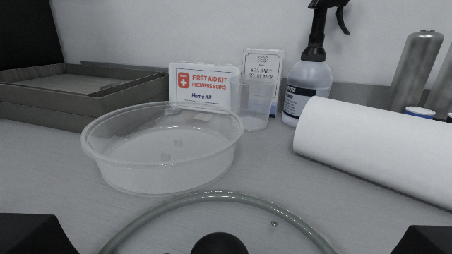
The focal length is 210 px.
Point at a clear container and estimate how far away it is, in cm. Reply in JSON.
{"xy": [137, 147], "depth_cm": 40.3}
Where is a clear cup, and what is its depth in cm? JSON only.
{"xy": [251, 91], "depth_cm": 44.9}
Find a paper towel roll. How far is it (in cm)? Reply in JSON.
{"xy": [419, 161], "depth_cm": 27.3}
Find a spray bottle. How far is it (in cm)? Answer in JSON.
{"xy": [306, 73], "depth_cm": 46.7}
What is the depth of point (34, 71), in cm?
67.7
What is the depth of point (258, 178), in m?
0.333
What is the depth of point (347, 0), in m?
0.446
